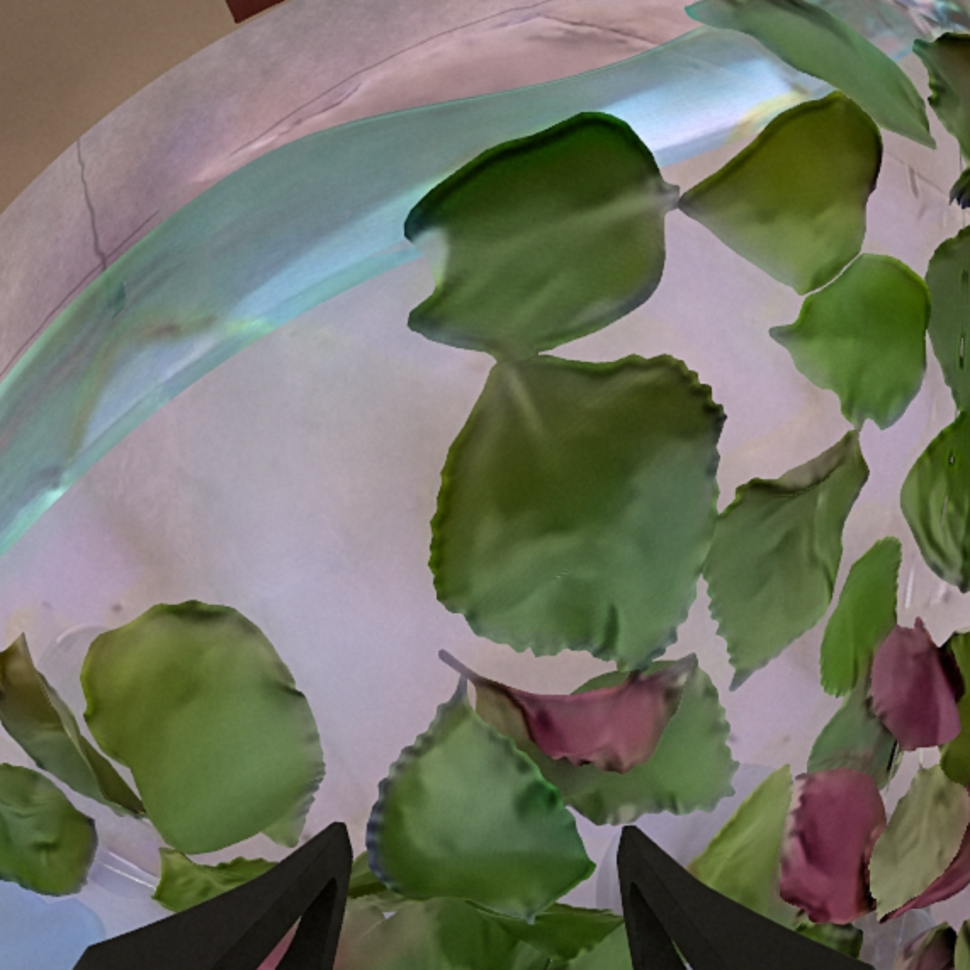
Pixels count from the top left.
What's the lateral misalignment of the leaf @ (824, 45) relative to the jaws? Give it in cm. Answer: Something like 9.3 cm right.
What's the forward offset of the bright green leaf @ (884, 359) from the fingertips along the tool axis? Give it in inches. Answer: 1.6 in or so.
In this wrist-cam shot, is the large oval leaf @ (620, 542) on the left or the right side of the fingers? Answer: Should be right.
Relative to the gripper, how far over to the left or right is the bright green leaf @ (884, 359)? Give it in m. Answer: That's 0.127 m right.
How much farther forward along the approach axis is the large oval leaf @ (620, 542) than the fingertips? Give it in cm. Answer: Estimated 1.7 cm.
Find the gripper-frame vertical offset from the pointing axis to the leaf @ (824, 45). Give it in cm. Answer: Shift 21.3 cm up.
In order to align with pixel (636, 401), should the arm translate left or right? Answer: Should be right.
